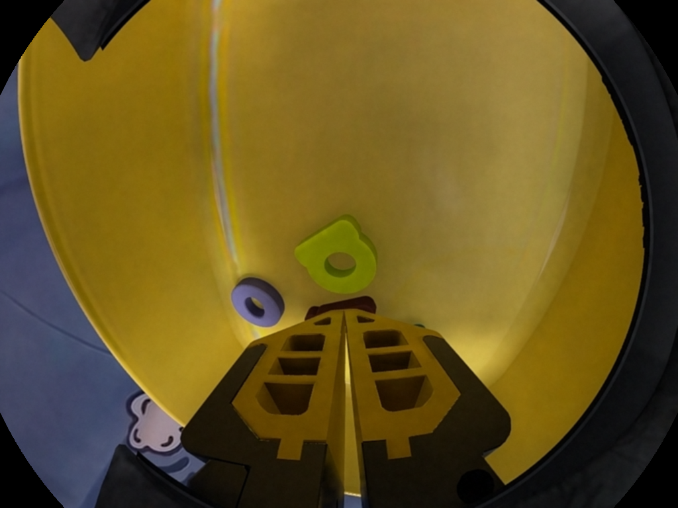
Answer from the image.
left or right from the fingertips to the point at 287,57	left
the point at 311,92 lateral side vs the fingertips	left
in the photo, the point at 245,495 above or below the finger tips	below
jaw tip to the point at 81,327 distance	21.8 centimetres
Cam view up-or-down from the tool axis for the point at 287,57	up
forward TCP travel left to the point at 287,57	0.9 centimetres
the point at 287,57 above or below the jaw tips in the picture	above
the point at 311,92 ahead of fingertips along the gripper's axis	0.8 centimetres
